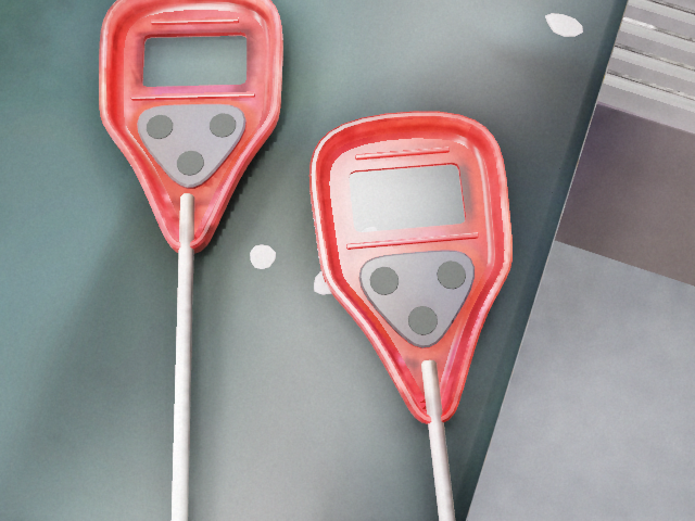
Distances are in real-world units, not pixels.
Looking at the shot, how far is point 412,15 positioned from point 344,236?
66 millimetres

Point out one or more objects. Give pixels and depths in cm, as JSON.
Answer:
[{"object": "red thermometer shell", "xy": [403, 192], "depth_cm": 18.7}]

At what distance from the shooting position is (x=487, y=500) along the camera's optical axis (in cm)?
89.0

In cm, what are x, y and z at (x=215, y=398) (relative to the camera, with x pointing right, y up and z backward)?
(-2.9, -3.0, -17.6)

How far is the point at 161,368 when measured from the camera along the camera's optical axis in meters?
0.178

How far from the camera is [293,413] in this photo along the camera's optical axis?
0.175 metres

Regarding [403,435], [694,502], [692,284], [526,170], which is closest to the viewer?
[403,435]

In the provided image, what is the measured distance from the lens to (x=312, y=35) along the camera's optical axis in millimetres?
207

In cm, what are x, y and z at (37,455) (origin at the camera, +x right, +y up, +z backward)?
(-6.6, -4.1, -17.2)

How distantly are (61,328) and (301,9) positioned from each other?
0.100m

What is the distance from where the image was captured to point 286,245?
188mm

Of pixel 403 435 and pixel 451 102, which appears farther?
pixel 451 102

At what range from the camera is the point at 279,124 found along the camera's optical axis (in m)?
0.199

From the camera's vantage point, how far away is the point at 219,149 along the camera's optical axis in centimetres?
19.0

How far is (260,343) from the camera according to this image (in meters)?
0.180

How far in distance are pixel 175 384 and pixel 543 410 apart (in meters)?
0.809

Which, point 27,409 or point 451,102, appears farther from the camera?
point 451,102

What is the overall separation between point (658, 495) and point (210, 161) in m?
0.848
